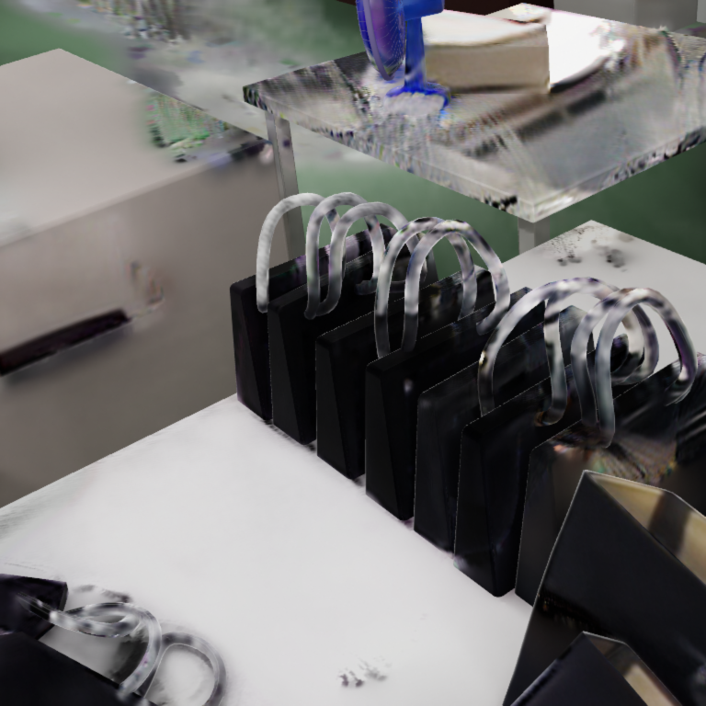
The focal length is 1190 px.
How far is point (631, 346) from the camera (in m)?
1.11
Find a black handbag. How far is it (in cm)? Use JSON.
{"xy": [447, 356], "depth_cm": 123.0}
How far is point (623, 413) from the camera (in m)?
1.08
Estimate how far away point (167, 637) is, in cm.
114.2
